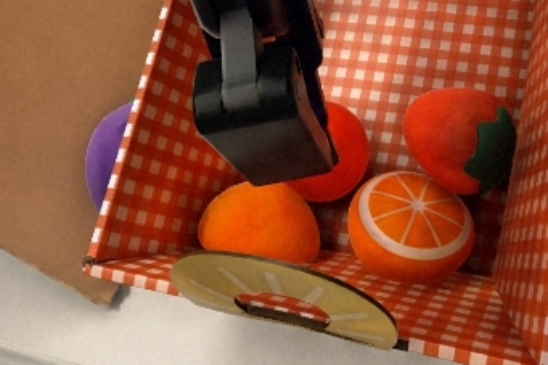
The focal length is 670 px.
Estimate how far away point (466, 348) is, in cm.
22.2
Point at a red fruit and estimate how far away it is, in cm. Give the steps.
Pixel: (450, 119)
Edge pixels: (404, 140), (517, 140)
Apparent span = 517 - 404 = 113 px
Real span ≈ 5.1 cm
Distance = focal length · real span / apparent span = 670 · 5.1 / 113 = 30.2 cm
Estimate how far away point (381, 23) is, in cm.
36.4
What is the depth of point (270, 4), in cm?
18.2
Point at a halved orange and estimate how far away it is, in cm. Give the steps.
Pixel: (429, 216)
Edge pixels: (349, 227), (474, 227)
Apparent span = 474 - 349 = 125 px
Real span ≈ 5.5 cm
Distance = focal length · real span / apparent span = 670 · 5.5 / 125 = 29.5 cm
